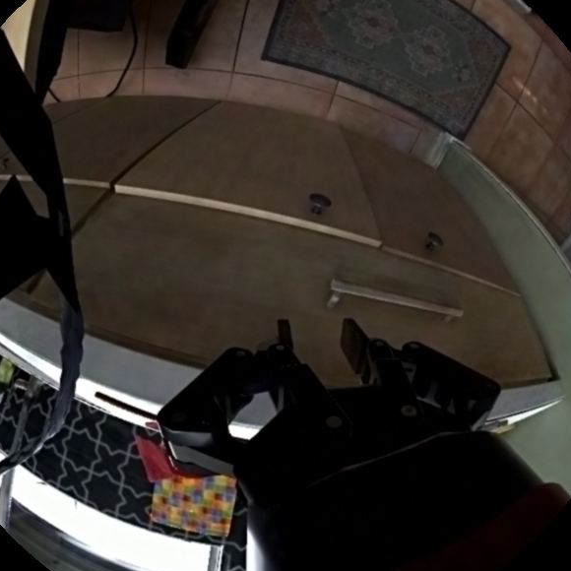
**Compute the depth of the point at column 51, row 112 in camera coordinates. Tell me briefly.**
Maybe 477 millimeters.

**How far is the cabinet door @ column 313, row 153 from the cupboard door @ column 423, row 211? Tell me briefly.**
Looks like 267 millimeters.

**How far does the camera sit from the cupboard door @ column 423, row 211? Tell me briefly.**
471 millimeters from the camera.

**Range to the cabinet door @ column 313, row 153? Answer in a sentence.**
The camera is 495 millimeters from the cabinet door @ column 313, row 153.

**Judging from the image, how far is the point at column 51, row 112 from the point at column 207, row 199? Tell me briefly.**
Roughly 898 millimeters.

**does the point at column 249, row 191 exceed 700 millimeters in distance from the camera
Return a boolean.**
False

